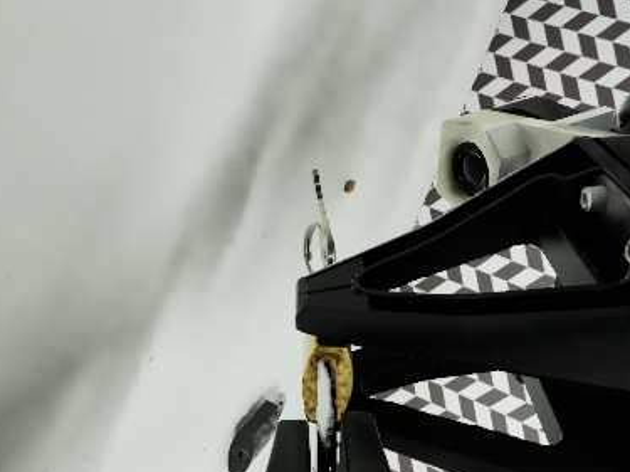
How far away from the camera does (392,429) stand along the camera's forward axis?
0.397 ft

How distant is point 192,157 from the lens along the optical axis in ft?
0.46

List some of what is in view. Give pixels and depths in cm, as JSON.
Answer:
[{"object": "keys", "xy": [326, 236], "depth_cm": 13.8}, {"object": "gold padlock", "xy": [318, 363], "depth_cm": 11.2}]

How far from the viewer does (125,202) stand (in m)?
0.12

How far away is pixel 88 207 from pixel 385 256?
6.5 centimetres

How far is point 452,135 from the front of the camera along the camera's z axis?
193 mm

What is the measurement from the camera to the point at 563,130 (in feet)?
0.56

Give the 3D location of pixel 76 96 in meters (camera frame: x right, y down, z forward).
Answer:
(-0.043, -0.025, 0.098)

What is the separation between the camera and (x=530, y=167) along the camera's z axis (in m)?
0.13

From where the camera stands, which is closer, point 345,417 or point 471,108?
point 345,417

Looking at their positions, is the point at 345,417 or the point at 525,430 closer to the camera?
the point at 345,417

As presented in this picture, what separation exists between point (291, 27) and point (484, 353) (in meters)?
0.11

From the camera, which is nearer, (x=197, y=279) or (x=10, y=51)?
(x=10, y=51)

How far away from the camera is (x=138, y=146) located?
119 millimetres

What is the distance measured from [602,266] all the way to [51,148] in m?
0.11

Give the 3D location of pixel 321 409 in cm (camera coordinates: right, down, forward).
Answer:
(0.1, 3.3, 10.0)

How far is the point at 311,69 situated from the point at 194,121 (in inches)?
2.71

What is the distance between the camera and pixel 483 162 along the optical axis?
188 millimetres
